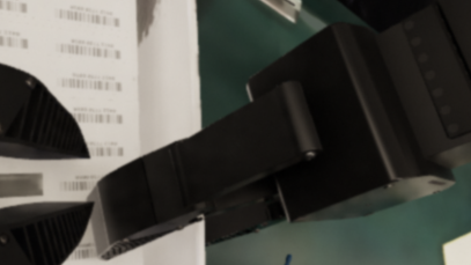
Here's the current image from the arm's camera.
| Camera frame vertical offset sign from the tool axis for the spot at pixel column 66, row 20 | Up |
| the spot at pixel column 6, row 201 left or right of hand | Left |
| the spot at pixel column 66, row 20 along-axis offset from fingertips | 1 inch |
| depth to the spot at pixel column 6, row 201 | 8 inches |
